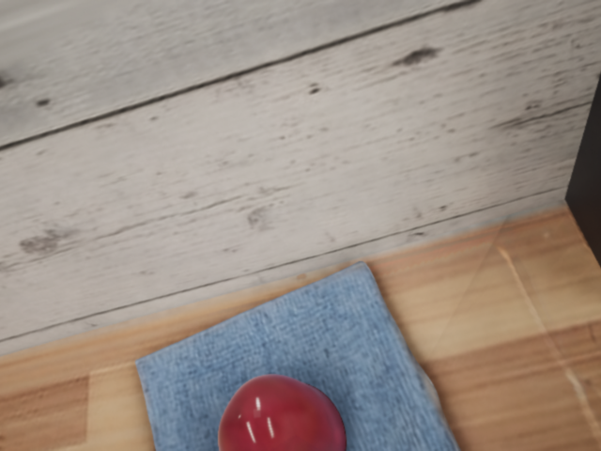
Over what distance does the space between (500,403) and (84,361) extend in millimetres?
175

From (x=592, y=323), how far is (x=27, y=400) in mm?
235

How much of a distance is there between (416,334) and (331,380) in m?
0.04

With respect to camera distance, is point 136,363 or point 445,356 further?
point 136,363

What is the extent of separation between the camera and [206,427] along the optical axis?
212mm

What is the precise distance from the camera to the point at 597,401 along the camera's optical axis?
0.628 ft

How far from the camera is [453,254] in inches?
9.13

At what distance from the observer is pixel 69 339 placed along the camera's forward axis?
257 millimetres

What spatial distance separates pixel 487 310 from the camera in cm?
21.6

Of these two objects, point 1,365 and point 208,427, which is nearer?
point 208,427

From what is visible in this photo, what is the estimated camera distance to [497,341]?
0.688 feet

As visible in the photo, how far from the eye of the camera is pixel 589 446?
0.608 ft

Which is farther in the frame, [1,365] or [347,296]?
[1,365]

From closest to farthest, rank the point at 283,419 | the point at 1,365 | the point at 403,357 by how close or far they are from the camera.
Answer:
1. the point at 283,419
2. the point at 403,357
3. the point at 1,365

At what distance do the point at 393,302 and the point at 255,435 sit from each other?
0.09 meters

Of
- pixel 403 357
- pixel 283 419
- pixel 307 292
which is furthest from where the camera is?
pixel 307 292

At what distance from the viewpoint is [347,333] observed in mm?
216

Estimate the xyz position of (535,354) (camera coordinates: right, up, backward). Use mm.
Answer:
(86, -47, -204)

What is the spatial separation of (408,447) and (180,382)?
9.2 centimetres

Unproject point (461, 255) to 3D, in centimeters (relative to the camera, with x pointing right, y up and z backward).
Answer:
(6.7, -1.2, -23.1)

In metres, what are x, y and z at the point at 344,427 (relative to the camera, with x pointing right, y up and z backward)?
(0.015, -0.072, -0.198)

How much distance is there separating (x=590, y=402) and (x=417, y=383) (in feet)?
0.19

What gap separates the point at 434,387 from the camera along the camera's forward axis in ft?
0.66
